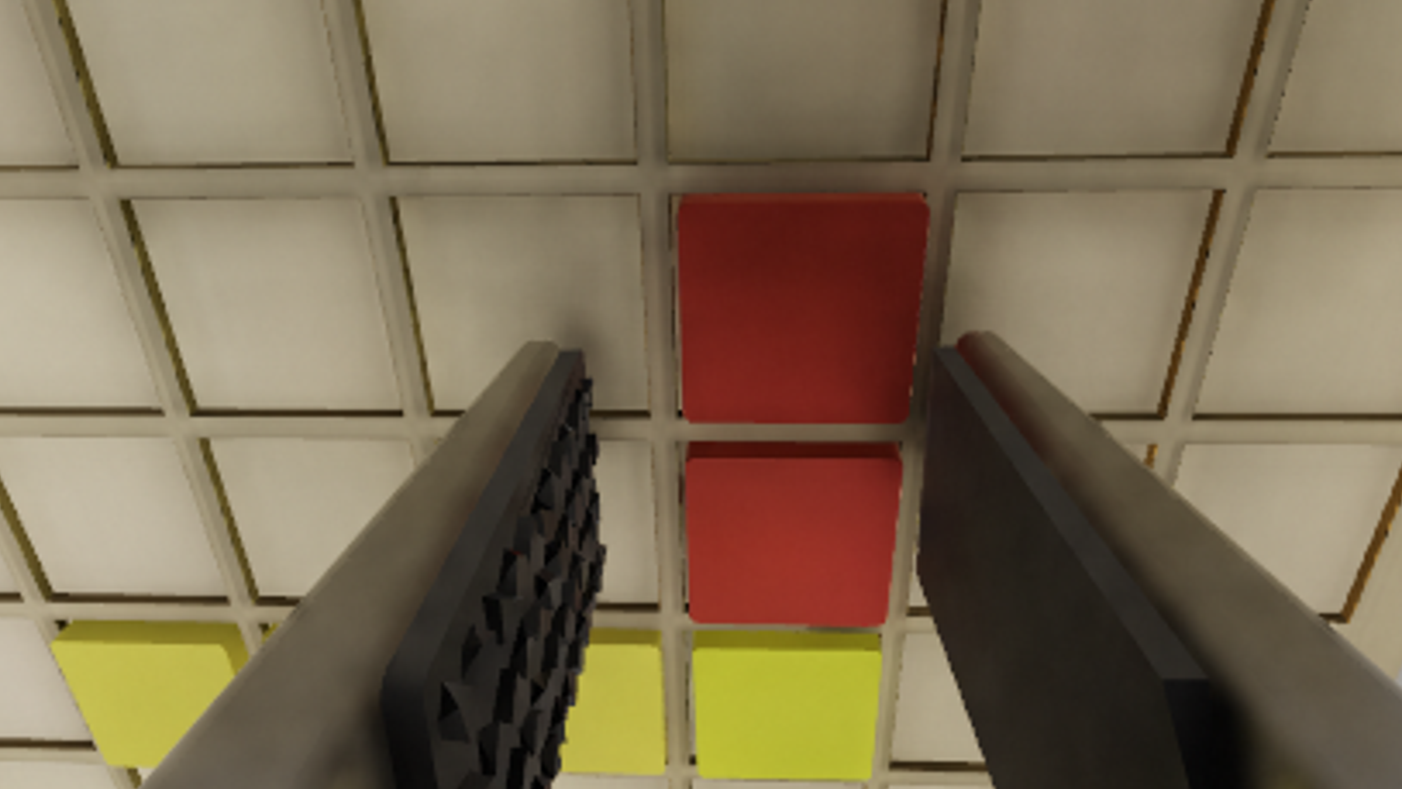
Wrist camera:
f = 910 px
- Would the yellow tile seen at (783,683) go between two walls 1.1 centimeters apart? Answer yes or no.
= No
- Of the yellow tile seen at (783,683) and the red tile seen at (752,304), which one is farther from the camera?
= yellow tile
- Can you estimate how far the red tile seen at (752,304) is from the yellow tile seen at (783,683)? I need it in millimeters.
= 55
